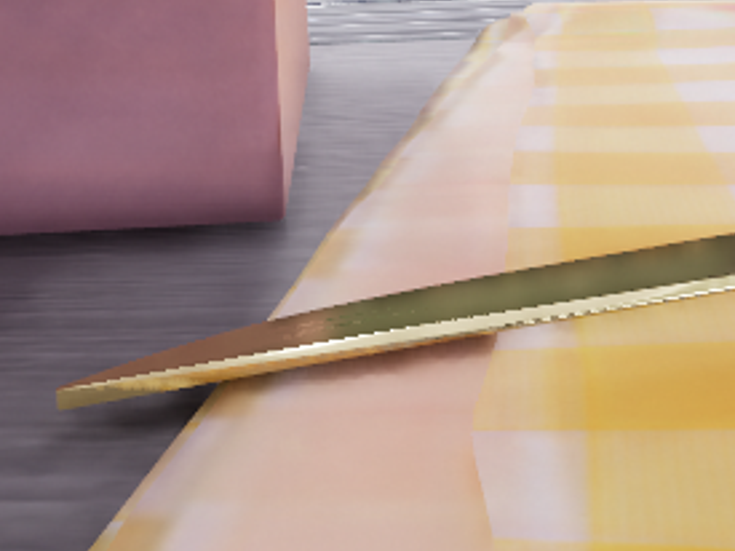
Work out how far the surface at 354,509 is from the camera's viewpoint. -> It's roughly 147 mm from the lens.
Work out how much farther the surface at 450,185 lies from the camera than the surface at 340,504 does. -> Close to 122 mm.
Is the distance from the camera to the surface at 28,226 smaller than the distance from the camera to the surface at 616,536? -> no
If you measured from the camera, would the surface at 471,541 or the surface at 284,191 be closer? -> I'd say the surface at 471,541.
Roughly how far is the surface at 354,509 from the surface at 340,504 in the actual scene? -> Just about 2 mm.
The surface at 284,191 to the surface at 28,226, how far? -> The distance is about 40 mm.
